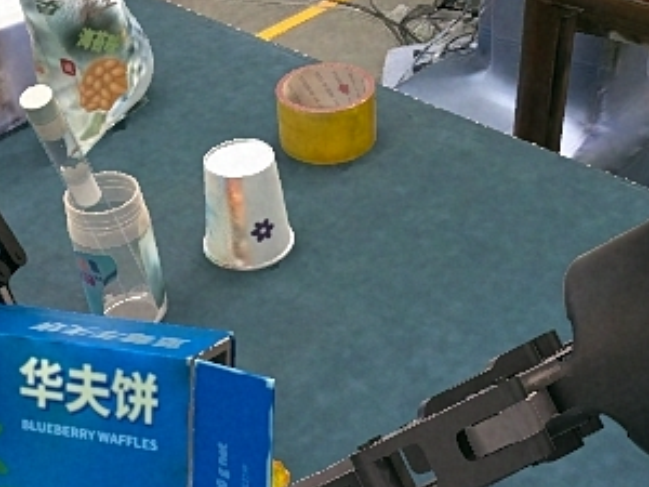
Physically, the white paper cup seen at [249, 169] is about 104 mm in length.
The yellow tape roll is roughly 89 mm across.
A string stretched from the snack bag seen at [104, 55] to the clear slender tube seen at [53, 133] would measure 347 mm.
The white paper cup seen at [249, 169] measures 62 mm across.
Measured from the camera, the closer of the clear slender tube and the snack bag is the clear slender tube.
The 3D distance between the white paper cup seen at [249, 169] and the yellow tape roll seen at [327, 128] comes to 145 mm.
